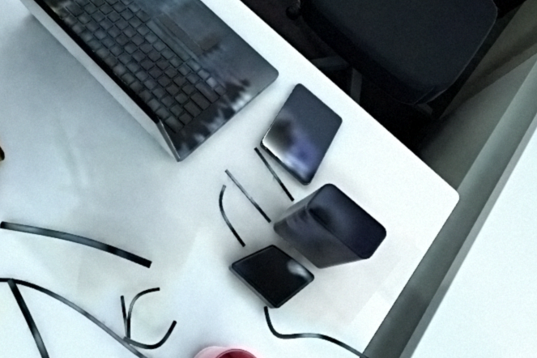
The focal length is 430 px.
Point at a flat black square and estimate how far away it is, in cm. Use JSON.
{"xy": [274, 271], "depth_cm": 54.5}
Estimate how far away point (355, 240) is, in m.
0.475
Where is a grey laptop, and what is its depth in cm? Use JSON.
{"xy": [174, 81], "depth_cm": 65.0}
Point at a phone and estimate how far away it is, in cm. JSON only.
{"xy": [309, 119], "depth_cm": 68.1}
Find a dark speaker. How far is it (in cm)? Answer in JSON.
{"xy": [325, 215], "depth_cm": 48.2}
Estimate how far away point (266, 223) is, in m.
0.600
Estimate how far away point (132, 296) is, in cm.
52.4
